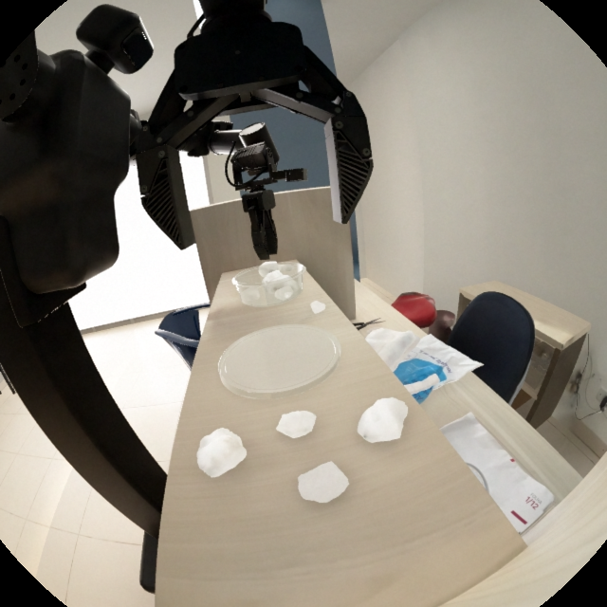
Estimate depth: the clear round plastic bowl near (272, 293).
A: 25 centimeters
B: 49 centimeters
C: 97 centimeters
B
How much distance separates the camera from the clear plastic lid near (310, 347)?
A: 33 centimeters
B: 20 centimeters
A
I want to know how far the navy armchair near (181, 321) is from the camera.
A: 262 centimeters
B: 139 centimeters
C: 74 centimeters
B
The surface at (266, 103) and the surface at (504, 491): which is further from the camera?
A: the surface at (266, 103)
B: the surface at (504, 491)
B
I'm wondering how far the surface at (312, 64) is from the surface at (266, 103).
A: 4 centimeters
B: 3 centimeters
A
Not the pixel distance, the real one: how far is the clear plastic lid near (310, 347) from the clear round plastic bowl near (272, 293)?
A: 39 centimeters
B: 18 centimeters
B
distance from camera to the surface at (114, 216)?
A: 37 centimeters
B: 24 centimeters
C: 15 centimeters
A
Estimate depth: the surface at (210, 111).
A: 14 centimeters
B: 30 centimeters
A
